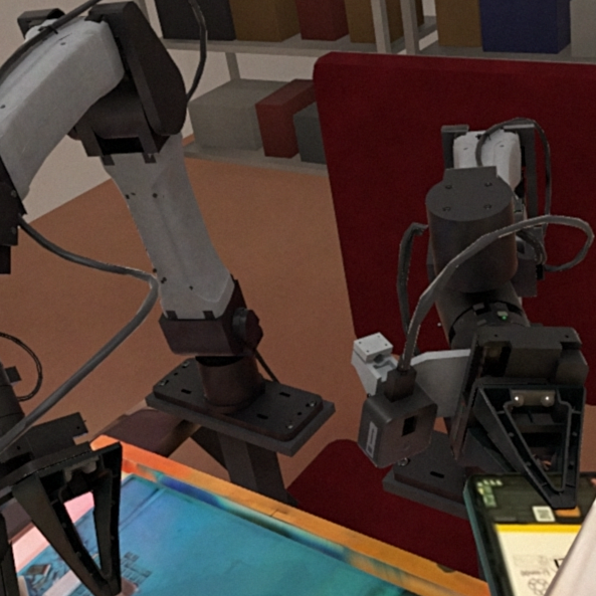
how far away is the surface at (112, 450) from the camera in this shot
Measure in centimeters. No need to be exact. about 53 centimetres
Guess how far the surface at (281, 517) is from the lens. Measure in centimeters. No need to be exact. about 83 centimetres
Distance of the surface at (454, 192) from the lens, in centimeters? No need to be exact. about 58 centimetres
